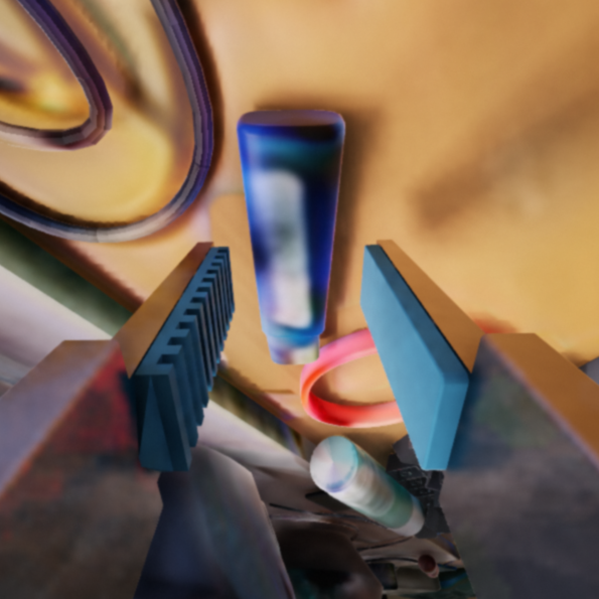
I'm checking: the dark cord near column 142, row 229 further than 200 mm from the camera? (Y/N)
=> N.
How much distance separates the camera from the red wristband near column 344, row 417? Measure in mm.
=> It's 161 mm away.
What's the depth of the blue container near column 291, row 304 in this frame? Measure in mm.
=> It's 101 mm away.
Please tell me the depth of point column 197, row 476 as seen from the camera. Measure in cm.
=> About 15.6 cm from the camera.
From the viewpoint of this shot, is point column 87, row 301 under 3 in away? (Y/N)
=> N.
